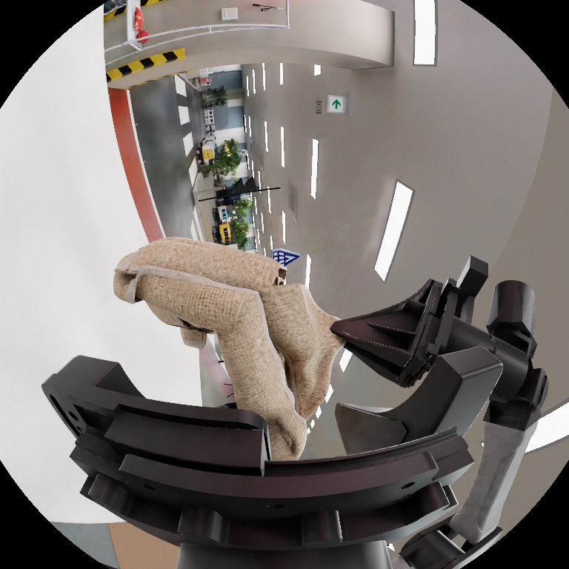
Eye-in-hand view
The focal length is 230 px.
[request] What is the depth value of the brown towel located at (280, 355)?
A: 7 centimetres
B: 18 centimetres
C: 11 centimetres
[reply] B
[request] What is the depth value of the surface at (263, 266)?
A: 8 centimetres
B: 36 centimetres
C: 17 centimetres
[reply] C
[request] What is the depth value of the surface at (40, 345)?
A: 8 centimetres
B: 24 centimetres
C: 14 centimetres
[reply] C
